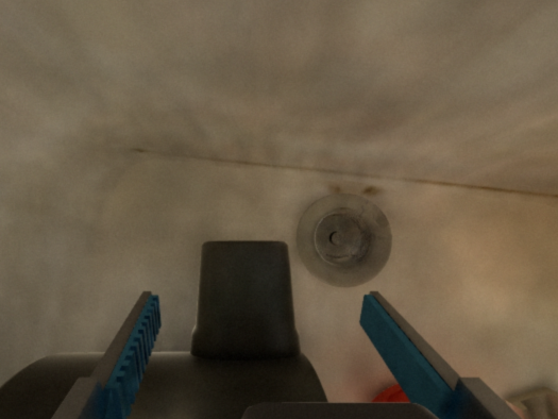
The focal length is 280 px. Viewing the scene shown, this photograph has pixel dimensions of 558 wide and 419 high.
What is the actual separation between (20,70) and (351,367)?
27.6cm

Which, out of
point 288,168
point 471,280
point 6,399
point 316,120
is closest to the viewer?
point 6,399

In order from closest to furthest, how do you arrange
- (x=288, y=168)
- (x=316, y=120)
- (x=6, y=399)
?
(x=6, y=399) < (x=316, y=120) < (x=288, y=168)

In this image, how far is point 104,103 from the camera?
0.159 meters

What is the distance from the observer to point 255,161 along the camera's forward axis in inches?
8.27

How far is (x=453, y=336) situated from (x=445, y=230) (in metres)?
0.079

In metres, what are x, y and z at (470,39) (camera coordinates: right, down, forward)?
(0.064, -0.059, 0.113)

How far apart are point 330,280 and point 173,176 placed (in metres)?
0.143

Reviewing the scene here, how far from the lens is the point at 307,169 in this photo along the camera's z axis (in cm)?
21.8

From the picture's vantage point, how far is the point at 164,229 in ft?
0.649

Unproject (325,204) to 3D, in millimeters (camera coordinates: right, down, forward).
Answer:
(32, -3, 226)

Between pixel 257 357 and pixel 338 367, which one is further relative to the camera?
pixel 338 367

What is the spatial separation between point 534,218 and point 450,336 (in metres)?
0.109

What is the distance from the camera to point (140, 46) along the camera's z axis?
4.45 inches

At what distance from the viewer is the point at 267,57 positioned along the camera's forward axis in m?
0.121

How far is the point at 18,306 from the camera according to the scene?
15.3 cm

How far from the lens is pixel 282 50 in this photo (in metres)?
0.117

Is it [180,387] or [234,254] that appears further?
[234,254]

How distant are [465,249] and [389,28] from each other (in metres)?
0.190

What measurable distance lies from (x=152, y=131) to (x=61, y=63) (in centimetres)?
6.7

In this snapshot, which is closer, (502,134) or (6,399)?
(6,399)

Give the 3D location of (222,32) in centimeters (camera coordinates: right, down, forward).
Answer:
(-2.3, -6.8, 10.7)

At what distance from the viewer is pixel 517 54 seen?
0.121 metres
